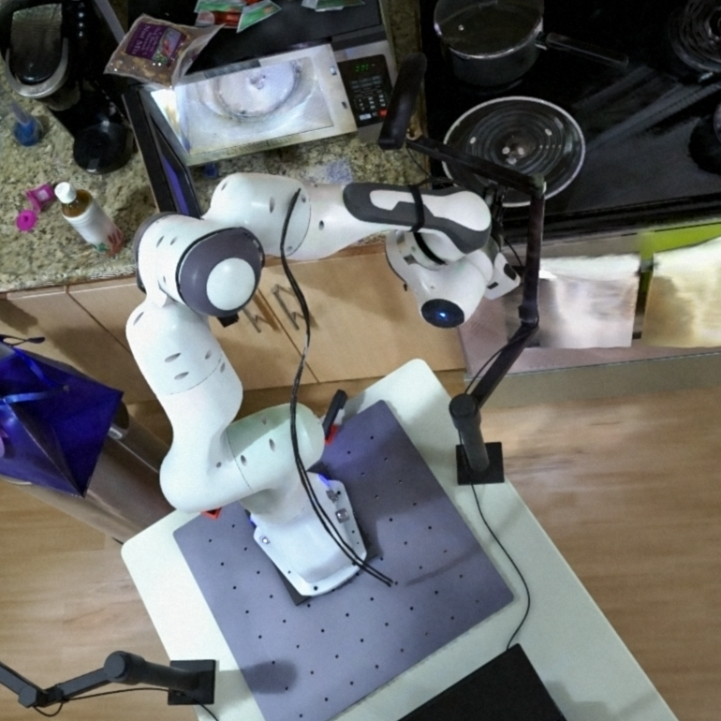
(1) Order the white towel at <595, 302> and the surface at <668, 350> by distance to the camera: which is closest? Format: JSON
Solution: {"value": "white towel at <595, 302>"}
(2) Order the grey pot at <531, 49> and the surface at <10, 296> by distance to the camera: which is closest? Format: JSON
Solution: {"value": "grey pot at <531, 49>"}
(3) Where along the depth axis is the surface at <644, 679>, counting from the camera (m)? Format: JSON
Solution: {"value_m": 1.51}
(4) How far into the scene is the surface at <698, 256>, counting from the camera (m)? Format: JSON
Solution: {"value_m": 1.67}
(5) The surface at <604, 273> is less than 1m from camera, true? Format: JSON
Solution: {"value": false}
(6) Work out how far the surface at <215, 18> is from the camera's viewpoint. I need it in m. Format: JSON
Solution: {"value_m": 1.72}
(7) What's the camera's distance to the surface at <212, 574> (m)? Format: JSON
Solution: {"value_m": 1.71}
